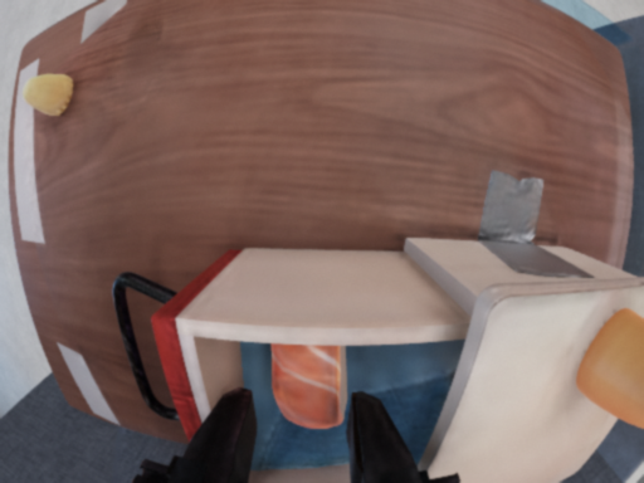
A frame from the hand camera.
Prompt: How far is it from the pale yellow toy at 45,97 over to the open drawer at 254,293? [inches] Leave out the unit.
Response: 7.8

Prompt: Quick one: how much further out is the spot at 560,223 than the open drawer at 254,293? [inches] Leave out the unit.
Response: 2.3

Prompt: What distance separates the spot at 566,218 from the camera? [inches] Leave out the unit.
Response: 6.0

